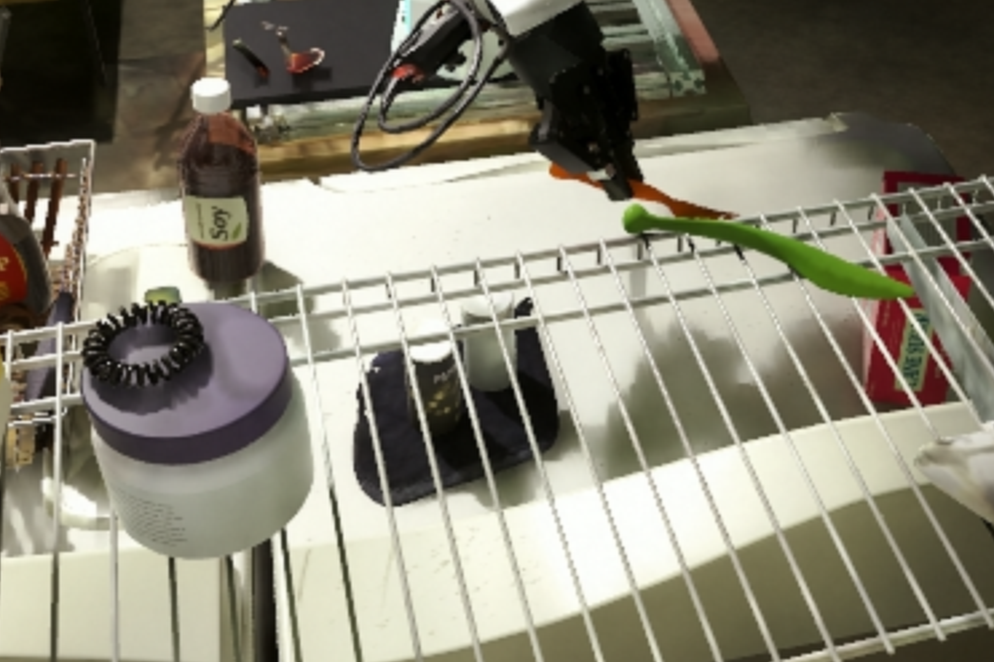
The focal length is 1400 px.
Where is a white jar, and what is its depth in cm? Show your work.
Location: (282, 473)
Endpoints: (112, 504), (312, 448)
Apparent size = sqrt((312 - 112)^2 + (504 - 448)^2) = 208 px
Physical size ≈ 9.0 cm
Distance from the camera = focal length * physical size / apparent size = 1400 * 9.0 / 208 = 60.6 cm
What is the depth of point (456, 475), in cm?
106.5
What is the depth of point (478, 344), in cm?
109.7
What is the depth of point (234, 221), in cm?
117.8
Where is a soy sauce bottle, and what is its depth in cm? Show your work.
Location: (204, 196)
Endpoints: (179, 184), (259, 177)
Apparent size = sqrt((259 - 179)^2 + (184 - 177)^2) = 80 px
Physical size ≈ 6.5 cm
Distance from the camera = focal length * physical size / apparent size = 1400 * 6.5 / 80 = 113.8 cm
